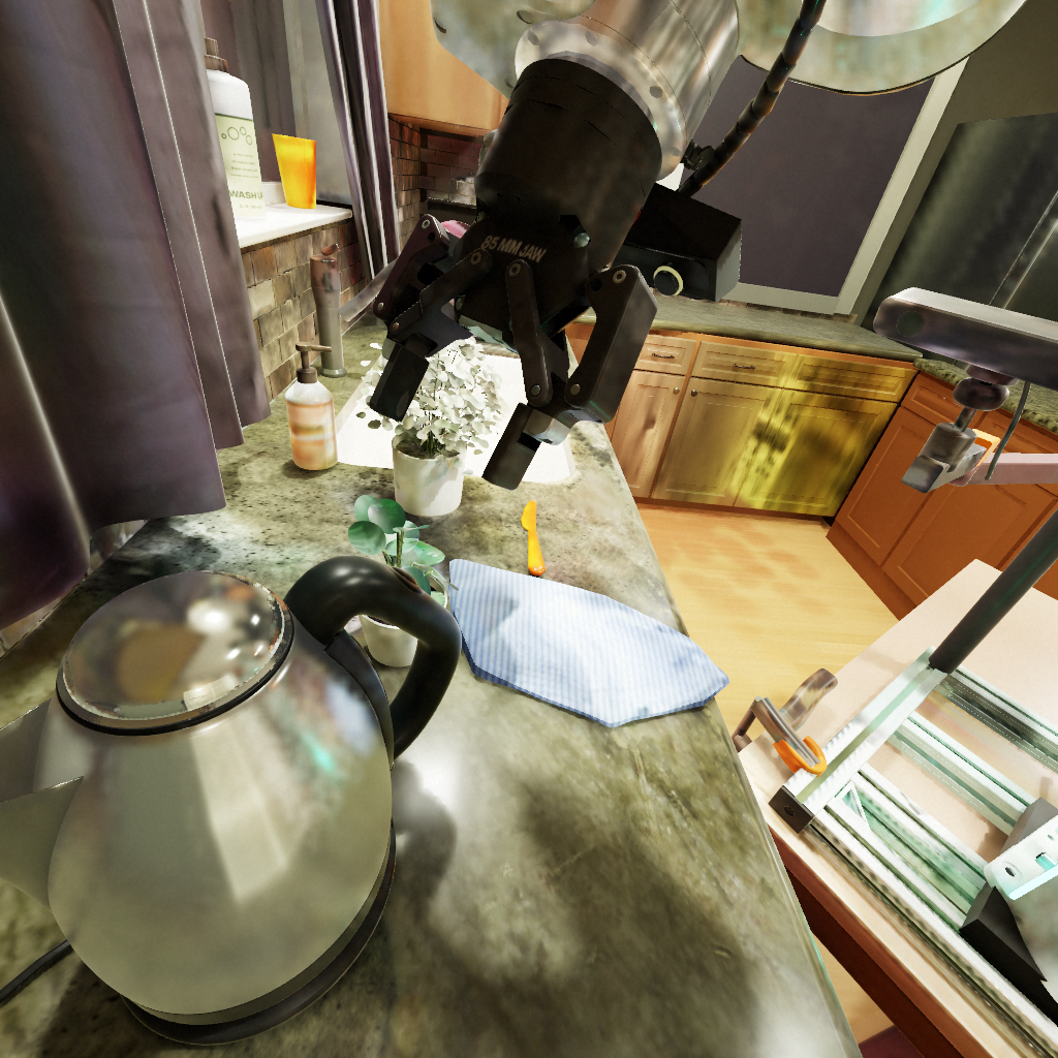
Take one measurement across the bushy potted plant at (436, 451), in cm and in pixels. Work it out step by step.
Real size ≈ 23.2 cm
Endpoints: (408, 513), (483, 350)
Size in pixels = sqrt((483 - 408)^2 + (513 - 350)^2) = 179 px
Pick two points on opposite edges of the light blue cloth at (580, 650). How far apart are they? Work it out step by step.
Real size ≈ 27.3 cm
Endpoints: (449, 600), (708, 700)
Size in pixels = sqrt((708 - 449)^2 + (700 - 600)^2) = 278 px
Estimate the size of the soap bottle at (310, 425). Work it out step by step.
Real size ≈ 12.3 cm
Endpoints: (307, 384), (315, 470)
Size in pixels = sqrt((315 - 307)^2 + (470 - 384)^2) = 86 px
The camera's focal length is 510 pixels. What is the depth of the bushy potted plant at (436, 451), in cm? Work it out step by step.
Depth = focal length * real size / size in pixels = 510 * 23.2 / 179 = 66.1 cm
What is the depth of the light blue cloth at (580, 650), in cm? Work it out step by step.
Depth = focal length * real size / size in pixels = 510 * 27.3 / 278 = 50.1 cm
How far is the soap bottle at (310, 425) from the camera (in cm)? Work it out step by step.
Depth = focal length * real size / size in pixels = 510 * 12.3 / 86 = 72.9 cm
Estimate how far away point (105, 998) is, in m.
0.27
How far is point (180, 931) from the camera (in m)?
0.20
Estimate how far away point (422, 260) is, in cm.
26.9
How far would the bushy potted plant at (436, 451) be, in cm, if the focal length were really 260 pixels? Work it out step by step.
Depth = focal length * real size / size in pixels = 260 * 23.2 / 179 = 33.7 cm
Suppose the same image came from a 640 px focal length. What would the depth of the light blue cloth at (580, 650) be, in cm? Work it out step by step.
Depth = focal length * real size / size in pixels = 640 * 27.3 / 278 = 62.8 cm
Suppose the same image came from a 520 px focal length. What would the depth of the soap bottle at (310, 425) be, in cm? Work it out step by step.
Depth = focal length * real size / size in pixels = 520 * 12.3 / 86 = 74.4 cm
